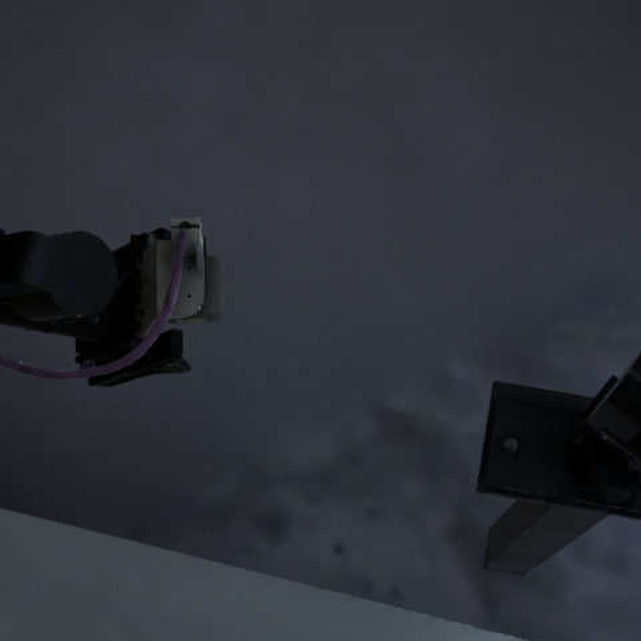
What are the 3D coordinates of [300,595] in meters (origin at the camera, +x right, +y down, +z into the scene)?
(-0.009, 0.124, 0.909)

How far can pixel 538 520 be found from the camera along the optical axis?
202.2cm

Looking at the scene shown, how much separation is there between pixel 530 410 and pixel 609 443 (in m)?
0.146

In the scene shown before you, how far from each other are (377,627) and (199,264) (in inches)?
20.74

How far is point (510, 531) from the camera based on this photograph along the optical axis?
229.0 centimetres

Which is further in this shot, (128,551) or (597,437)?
(597,437)

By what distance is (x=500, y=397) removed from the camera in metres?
1.742

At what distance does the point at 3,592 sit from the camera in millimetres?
907

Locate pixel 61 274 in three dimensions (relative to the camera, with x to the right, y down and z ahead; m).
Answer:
(-0.171, -0.031, 1.332)

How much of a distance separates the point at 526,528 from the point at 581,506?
1.311 feet

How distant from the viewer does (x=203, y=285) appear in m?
1.392

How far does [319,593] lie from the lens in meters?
0.909

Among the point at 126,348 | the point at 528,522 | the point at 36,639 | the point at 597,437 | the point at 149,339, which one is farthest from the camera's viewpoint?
the point at 528,522

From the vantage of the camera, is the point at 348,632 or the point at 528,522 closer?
the point at 348,632

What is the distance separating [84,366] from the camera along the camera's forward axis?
1481mm

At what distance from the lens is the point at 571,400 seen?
1.742m

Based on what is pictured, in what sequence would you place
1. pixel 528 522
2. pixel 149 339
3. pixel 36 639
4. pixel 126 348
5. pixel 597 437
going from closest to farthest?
pixel 36 639 < pixel 149 339 < pixel 126 348 < pixel 597 437 < pixel 528 522

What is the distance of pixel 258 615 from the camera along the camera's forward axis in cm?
90.7

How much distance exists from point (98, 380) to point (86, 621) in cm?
59.4

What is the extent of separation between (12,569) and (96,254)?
467mm

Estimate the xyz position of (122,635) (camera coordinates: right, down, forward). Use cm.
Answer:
(-8.9, 14.1, 90.4)

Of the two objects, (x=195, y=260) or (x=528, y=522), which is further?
(x=528, y=522)
